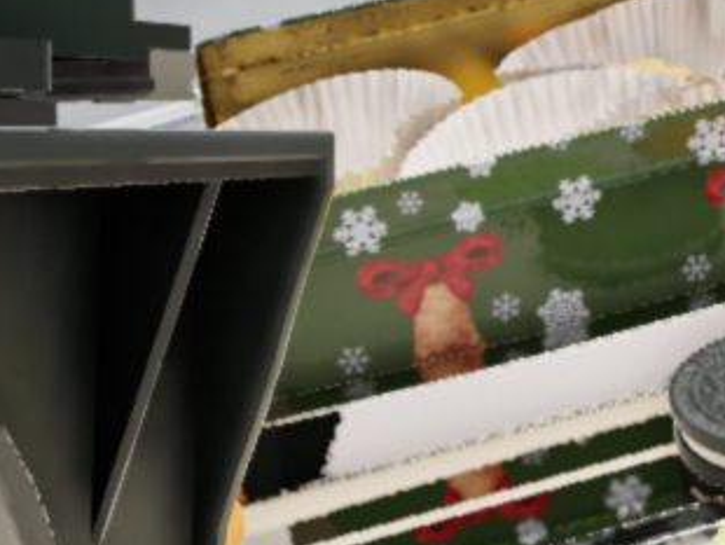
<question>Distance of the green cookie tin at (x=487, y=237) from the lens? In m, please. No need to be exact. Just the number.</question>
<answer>0.32</answer>
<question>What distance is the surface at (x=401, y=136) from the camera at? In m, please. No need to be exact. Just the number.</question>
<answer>0.42</answer>
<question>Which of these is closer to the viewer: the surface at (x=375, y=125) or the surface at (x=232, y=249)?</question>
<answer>surface at (x=232, y=249)</answer>
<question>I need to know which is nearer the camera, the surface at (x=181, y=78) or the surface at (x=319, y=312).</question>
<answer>surface at (x=181, y=78)</answer>
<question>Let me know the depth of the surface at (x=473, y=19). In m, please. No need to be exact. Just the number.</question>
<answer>0.48</answer>
